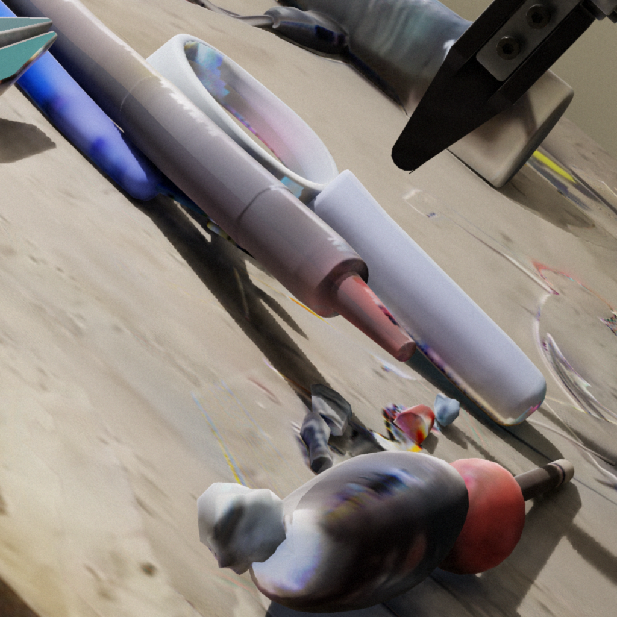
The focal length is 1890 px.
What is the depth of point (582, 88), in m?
1.052
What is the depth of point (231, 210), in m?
0.435
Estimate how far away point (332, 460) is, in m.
0.408
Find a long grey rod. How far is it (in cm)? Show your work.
Pixel: (220, 183)
Edges: (189, 197), (237, 144)
Size in the image = √((237 − 189)² + (197 − 144)²) = 72 px
True size ≈ 1.7 cm
Distance = focal length × true size ÷ size in the image = 1890 × 1.7 ÷ 72 = 44.6 cm
